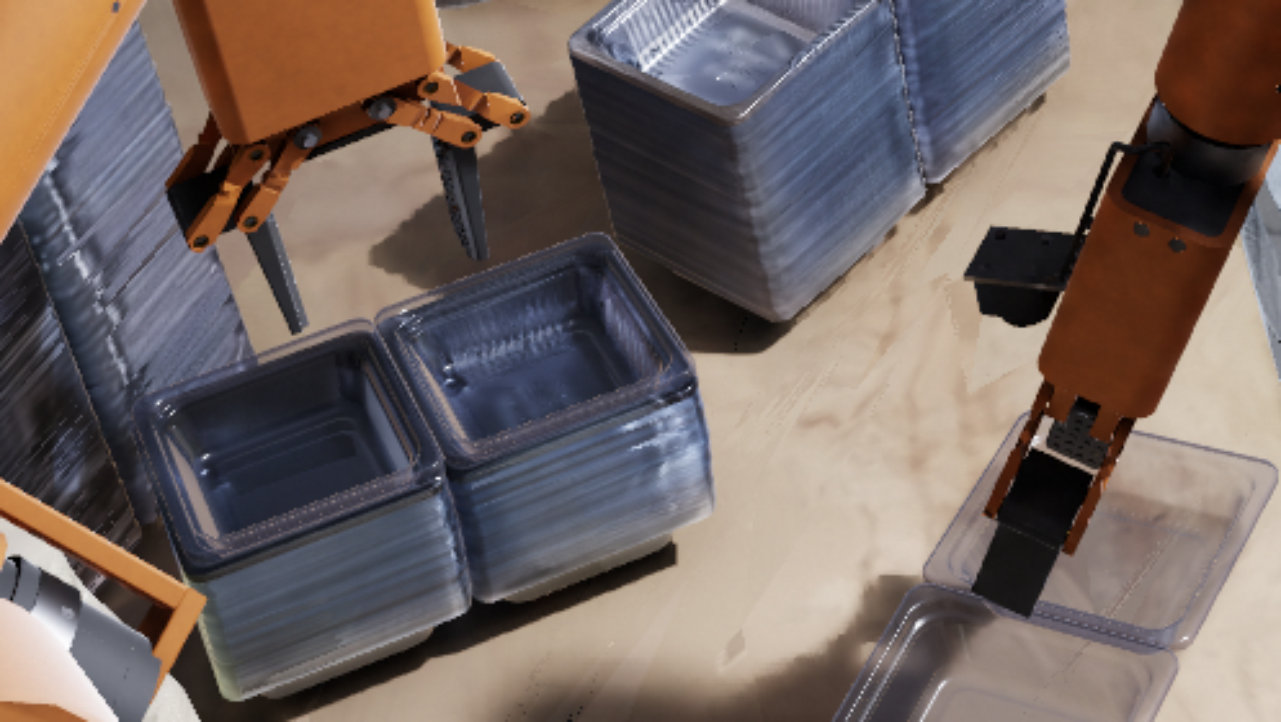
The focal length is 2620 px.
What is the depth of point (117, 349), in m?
1.114
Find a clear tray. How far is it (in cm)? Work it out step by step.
Location: (228, 437)
Opposite edges: (157, 484), (652, 299)
Size in pixels = √((652 - 157)² + (484 - 299)²) = 528 px
Real size ≈ 20.8 cm
Depth = focal length × real size / size in pixels = 2620 × 20.8 / 528 = 103.2 cm
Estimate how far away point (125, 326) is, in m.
1.117
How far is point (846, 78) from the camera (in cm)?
110.9
